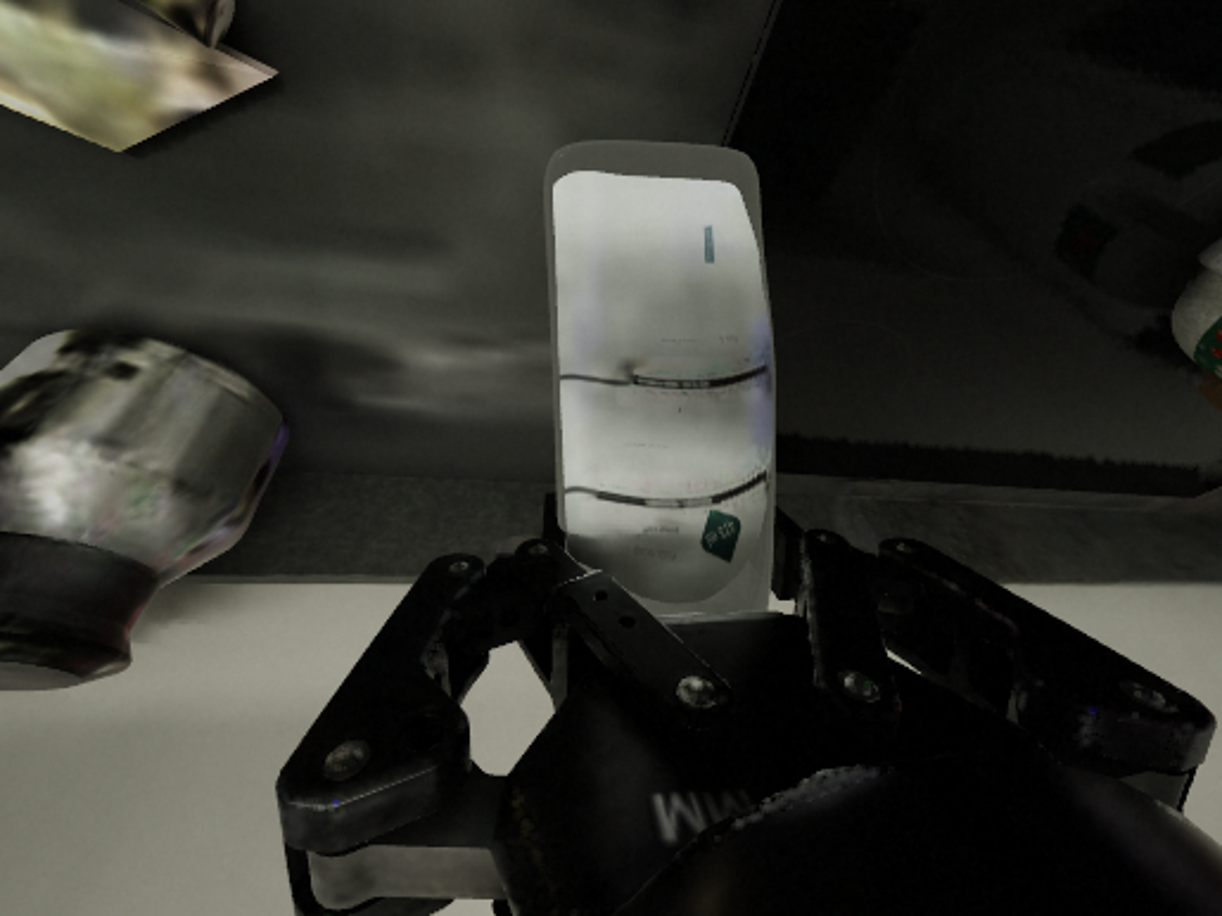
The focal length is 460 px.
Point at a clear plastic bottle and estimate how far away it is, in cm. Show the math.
Location: (684, 297)
Opposite edges: (552, 381), (775, 372)
Size in pixels = sqrt((775 - 552)^2 + (381 - 372)^2) = 223 px
Physical size ≈ 6.8 cm
Depth = focal length * physical size / size in pixels = 460 * 6.8 / 223 = 14.0 cm
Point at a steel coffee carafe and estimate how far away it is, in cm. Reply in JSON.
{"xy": [24, 482], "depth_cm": 24.5}
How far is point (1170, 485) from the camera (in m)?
0.575
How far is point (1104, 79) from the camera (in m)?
0.226
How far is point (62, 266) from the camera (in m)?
0.269
